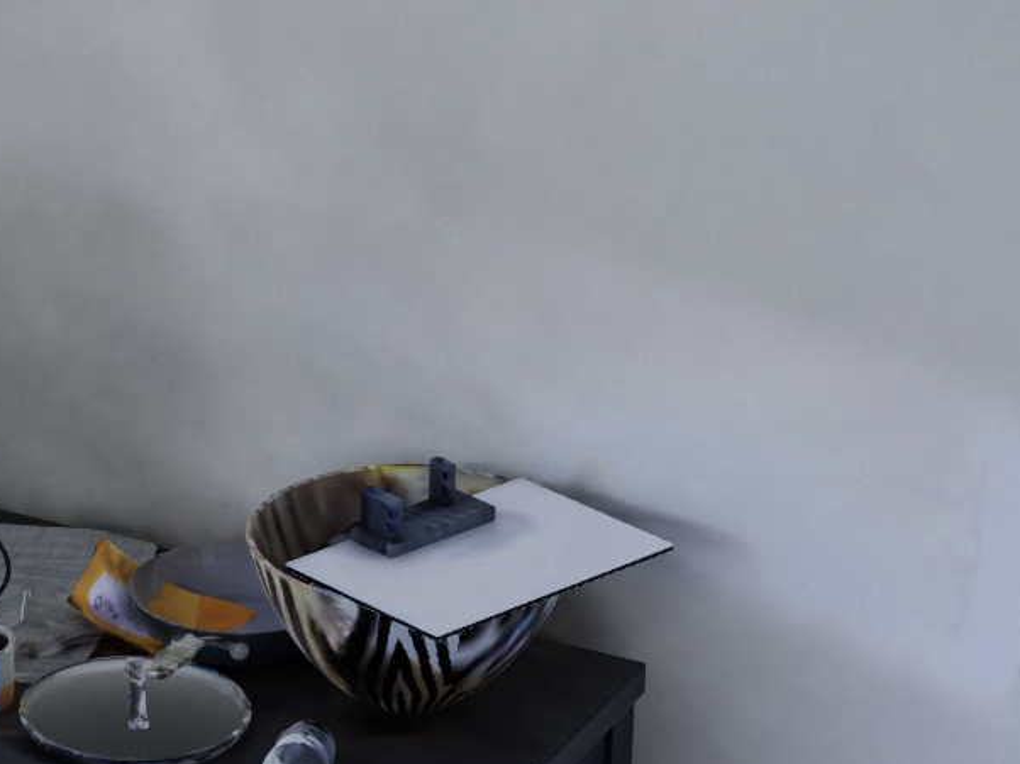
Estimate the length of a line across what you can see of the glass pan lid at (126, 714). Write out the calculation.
Physical size ≈ 20.9 cm
Edge pixels: (20, 714), (250, 714)
Size in the image = 250 - 20 = 230 px
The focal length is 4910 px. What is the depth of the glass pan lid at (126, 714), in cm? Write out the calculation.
Depth = focal length · physical size / size in the image = 4910 · 20.9 / 230 = 446.2 cm
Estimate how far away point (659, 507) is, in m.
4.563
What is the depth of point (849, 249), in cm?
437.5
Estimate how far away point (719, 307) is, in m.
4.458
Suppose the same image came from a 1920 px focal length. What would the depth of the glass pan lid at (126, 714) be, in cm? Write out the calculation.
Depth = focal length · physical size / size in the image = 1920 · 20.9 / 230 = 174.5 cm
